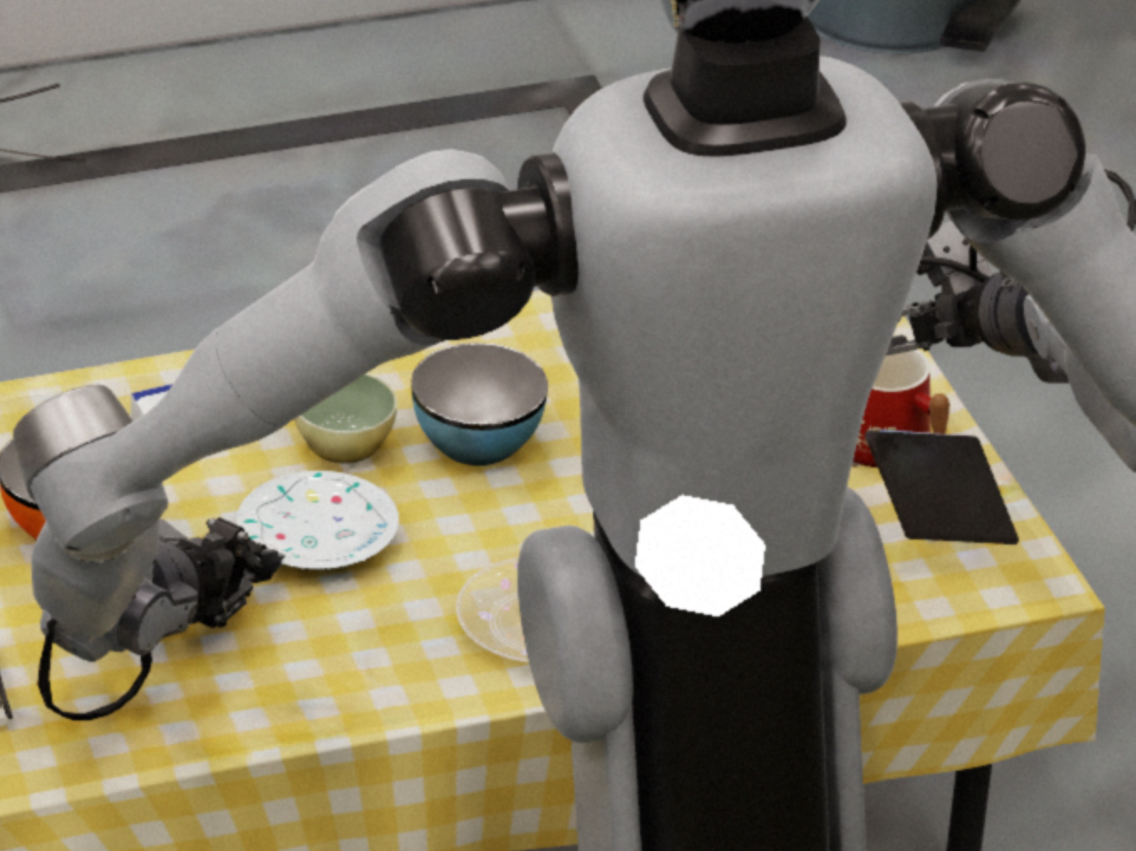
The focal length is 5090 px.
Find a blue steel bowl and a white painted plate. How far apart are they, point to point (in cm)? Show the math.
Blue steel bowl: pixel (463, 412), depth ≈ 460.2 cm
White painted plate: pixel (314, 503), depth ≈ 449.1 cm
Difference in the image plane ≈ 15.3 cm
Depth difference = 460.2 - 449.1 = 11.1 cm
Total distance = √(difference in the image plane² + depth difference²) = √(15.3² + 11.1²) = 18.9 cm
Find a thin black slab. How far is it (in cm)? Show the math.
Location: (940, 486)
Edges: (893, 506), (990, 468)
Size in pixels = √((990 - 893)² + (506 - 468)²) = 104 px
Real size ≈ 9.0 cm
Distance = focal length × real size / size in pixels = 5090 × 9.0 / 104 = 440.5 cm
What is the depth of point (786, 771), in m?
3.91
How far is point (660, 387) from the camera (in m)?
3.68
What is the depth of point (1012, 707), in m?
4.46
